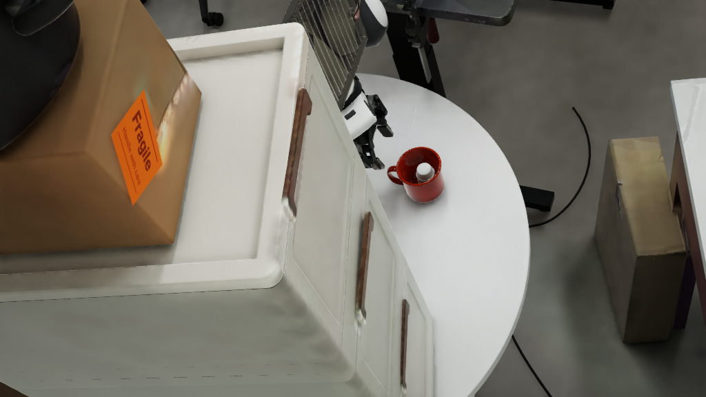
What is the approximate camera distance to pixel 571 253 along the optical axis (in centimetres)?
235.5

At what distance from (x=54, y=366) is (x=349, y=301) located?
1.177 ft

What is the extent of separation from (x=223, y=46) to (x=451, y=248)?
84.1 centimetres

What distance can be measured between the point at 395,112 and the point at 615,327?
898 millimetres

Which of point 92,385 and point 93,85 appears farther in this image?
point 92,385

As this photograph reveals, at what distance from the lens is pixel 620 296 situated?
2.095 m

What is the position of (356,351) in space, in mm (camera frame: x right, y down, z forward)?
(4, 181, 986)

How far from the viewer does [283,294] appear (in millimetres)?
769

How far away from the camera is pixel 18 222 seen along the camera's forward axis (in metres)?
0.768

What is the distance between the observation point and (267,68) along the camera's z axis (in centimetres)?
87.6

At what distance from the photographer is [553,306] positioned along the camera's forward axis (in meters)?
2.291

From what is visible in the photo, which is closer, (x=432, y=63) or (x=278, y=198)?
(x=278, y=198)

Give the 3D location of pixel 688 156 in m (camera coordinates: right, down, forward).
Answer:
(0.638, -0.079, 1.585)

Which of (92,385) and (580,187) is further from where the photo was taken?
(580,187)

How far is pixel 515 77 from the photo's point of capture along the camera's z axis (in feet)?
8.889

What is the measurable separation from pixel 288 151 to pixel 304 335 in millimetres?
192

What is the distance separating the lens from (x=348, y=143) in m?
1.028

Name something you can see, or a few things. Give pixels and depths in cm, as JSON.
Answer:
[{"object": "office chair", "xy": [210, 21], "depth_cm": 314.7}, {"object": "carton", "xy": [630, 225], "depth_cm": 184.6}, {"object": "clamp", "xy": [420, 24], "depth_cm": 170.3}, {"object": "red cup", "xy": [407, 174], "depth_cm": 170.6}]
